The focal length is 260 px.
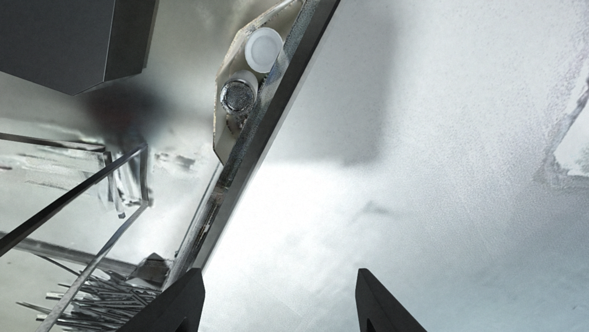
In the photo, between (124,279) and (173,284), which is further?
(124,279)

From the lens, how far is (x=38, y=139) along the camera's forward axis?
791 millimetres

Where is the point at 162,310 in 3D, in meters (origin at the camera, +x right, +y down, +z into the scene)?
(-0.034, 0.037, 0.066)

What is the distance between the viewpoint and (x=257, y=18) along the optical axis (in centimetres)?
58.9

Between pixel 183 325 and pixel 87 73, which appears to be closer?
pixel 183 325

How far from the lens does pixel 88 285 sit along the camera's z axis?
1.141 meters

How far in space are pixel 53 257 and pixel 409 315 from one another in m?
1.468

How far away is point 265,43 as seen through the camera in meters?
0.583

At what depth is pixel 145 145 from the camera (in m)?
0.918

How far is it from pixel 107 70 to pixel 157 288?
991 mm

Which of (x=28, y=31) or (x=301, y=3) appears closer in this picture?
(x=28, y=31)

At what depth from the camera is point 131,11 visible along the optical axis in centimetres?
62.3

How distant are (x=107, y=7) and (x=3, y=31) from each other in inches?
8.91

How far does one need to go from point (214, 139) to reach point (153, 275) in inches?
32.54

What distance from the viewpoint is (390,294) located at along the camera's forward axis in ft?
0.240

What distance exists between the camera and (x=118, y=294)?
1.170 meters

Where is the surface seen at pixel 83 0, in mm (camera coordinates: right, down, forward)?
(-443, -347, 543)
